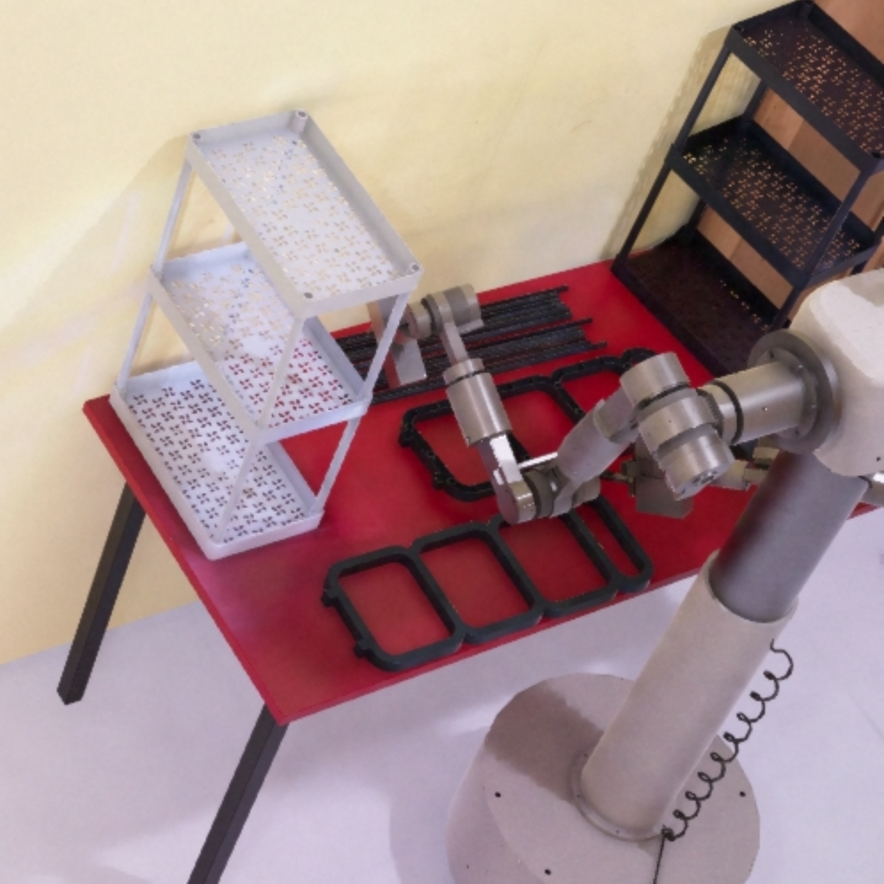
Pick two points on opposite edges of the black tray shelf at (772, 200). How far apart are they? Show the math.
Real span ≈ 62.7 cm
Endpoints: (694, 354), (855, 37)
Span in the image = sqrt((855 - 694)^2 + (354 - 37)^2) = 356 px
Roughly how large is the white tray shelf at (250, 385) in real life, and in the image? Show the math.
Real span ≈ 66.5 cm
Endpoints: (201, 548), (325, 137)
Span in the image = sqrt((325 - 201)^2 + (548 - 137)^2) = 429 px
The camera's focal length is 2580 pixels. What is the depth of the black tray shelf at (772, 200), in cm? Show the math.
Depth = focal length * real span / span in the image = 2580 * 62.7 / 356 = 454.4 cm
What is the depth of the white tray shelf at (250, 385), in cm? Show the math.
Depth = focal length * real span / span in the image = 2580 * 66.5 / 429 = 399.9 cm
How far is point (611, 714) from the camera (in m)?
4.587
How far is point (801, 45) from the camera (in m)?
4.349
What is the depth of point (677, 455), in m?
3.438
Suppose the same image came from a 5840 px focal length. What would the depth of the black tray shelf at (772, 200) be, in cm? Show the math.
Depth = focal length * real span / span in the image = 5840 * 62.7 / 356 = 1028.6 cm
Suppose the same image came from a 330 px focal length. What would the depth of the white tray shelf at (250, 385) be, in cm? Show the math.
Depth = focal length * real span / span in the image = 330 * 66.5 / 429 = 51.2 cm
